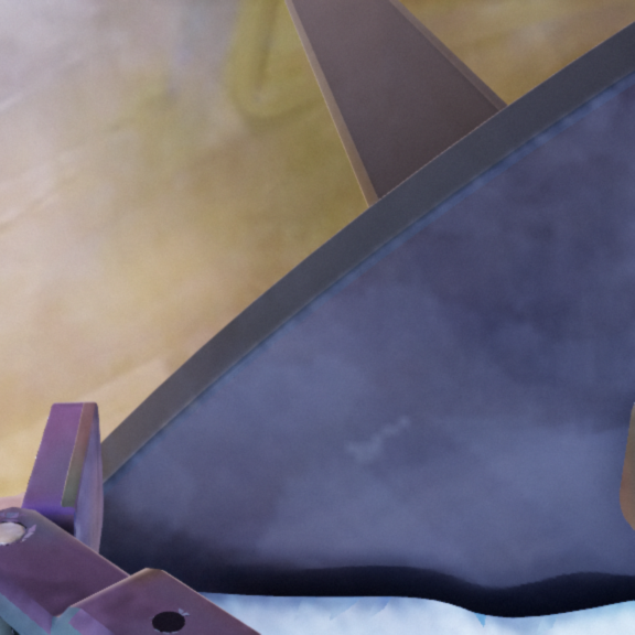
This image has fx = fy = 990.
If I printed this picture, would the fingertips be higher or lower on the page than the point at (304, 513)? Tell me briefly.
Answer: In the picture, the fingertips appear higher than the point at (304, 513).
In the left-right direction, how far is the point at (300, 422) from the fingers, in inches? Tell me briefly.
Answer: Close to 0.3 in left.
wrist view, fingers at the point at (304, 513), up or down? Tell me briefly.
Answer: Shift down.
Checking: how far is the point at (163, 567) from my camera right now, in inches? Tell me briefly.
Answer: Somewhere near 7.7 in.
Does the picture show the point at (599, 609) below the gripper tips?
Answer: Yes.
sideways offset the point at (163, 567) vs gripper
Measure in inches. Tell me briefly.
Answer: Roughly 1.3 in left.
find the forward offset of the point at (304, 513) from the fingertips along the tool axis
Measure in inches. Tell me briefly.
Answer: Something like 0.4 in.
